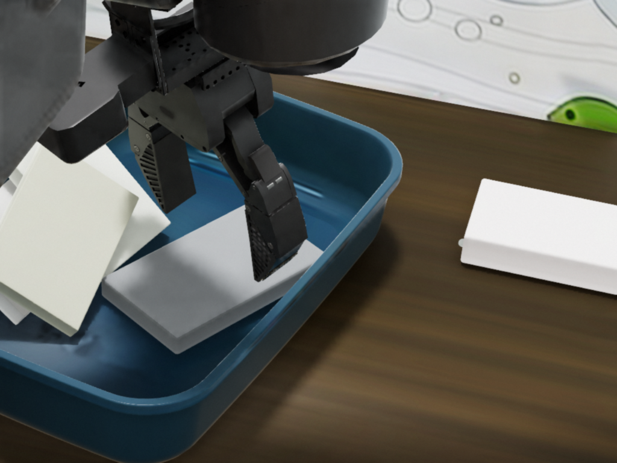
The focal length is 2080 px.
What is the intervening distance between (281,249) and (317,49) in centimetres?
44.2

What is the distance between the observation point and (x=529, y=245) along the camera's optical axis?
1.45 metres

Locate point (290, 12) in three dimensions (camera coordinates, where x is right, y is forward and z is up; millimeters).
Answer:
(-8, 870, 91)

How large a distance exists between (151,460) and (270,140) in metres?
0.33

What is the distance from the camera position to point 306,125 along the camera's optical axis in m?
1.49

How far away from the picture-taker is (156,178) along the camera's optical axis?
4.582 feet

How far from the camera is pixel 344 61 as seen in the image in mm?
914

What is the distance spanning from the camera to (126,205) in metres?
1.41

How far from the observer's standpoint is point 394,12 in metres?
1.60

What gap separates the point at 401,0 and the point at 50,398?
0.50m

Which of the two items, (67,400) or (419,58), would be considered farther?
(419,58)

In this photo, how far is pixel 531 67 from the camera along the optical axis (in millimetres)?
1604

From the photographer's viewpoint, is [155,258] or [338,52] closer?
[338,52]

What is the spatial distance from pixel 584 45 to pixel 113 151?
0.37 meters

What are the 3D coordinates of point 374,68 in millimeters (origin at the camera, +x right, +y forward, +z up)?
(52, 1629, 128)

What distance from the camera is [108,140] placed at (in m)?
1.21

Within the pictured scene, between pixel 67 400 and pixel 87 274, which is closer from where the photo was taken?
pixel 67 400
